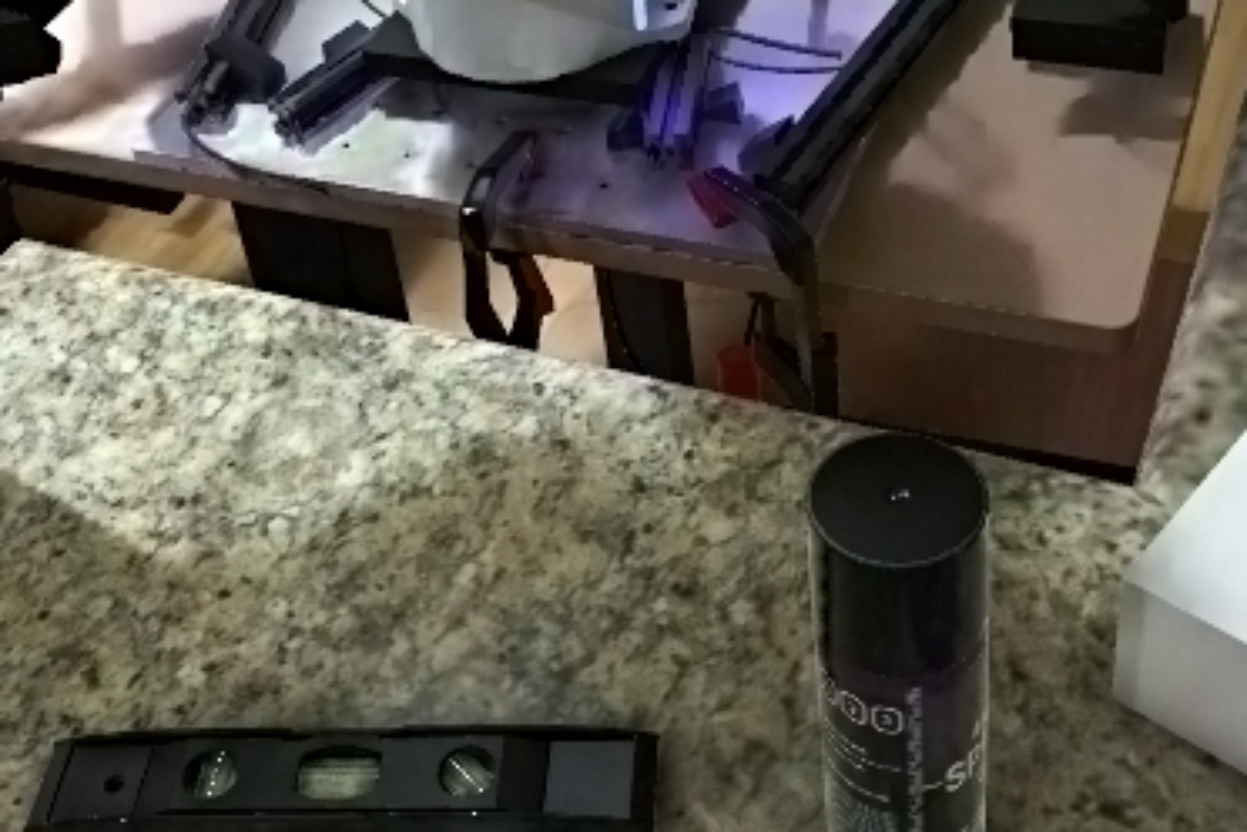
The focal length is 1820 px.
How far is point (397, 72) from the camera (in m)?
1.045
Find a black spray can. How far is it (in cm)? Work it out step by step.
Location: (883, 726)
Endpoints: (825, 774), (985, 770)
Span in the image = √((985 − 825)² + (774 − 770)²) = 160 px
Physical span ≈ 4.9 cm
Depth = focal length × physical span ÷ span in the image = 1820 × 4.9 ÷ 160 = 55.7 cm
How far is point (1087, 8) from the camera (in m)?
1.020
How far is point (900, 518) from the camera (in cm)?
50.4
